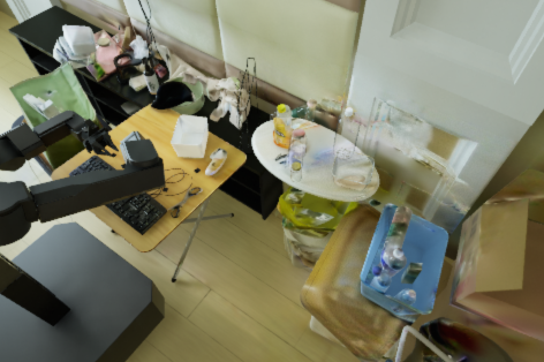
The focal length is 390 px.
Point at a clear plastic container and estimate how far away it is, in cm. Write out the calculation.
Position in the image: (350, 166)
Opposite edges: (333, 165), (372, 175)
Size in pixels = √((372 − 333)² + (175 − 165)²) = 40 px
Real size ≈ 14.6 cm
Distance from the camera = focal length × real size ÷ size in pixels = 390 × 14.6 ÷ 40 = 142.3 cm
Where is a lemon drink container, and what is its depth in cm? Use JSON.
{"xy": [282, 126], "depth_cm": 147.0}
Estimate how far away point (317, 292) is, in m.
1.509
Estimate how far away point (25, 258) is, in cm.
165.8
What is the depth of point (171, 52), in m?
2.032
